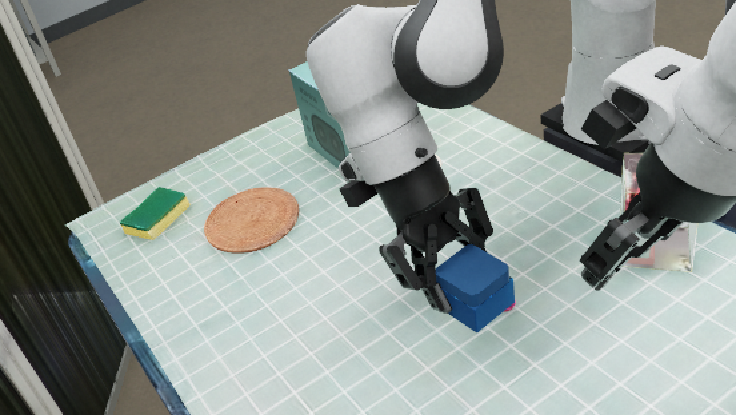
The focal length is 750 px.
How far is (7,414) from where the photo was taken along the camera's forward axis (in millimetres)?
1412

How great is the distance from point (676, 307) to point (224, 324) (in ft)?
1.872

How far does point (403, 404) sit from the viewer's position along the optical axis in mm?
885

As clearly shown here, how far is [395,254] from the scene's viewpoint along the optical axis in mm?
824

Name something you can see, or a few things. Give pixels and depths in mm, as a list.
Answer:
- blue box (490, 290): 831 mm
- reddish-brown disc (234, 230): 1180 mm

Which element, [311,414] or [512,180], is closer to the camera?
[311,414]

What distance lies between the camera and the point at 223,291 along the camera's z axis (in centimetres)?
108.2

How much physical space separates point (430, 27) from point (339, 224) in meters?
0.518

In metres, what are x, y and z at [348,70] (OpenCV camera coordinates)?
(-0.021, -0.141, 0.773)

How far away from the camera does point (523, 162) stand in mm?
1209

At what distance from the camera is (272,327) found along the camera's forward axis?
1012 millimetres

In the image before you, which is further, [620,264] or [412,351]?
[412,351]

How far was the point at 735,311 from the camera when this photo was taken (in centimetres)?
92.2

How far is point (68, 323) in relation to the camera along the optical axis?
167.3 cm

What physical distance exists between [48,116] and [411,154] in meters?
1.197

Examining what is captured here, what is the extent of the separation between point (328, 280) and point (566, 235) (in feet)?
1.086

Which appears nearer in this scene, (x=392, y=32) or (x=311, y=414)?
(x=392, y=32)

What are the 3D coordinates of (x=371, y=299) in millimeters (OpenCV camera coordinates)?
(2, 124, 1025)
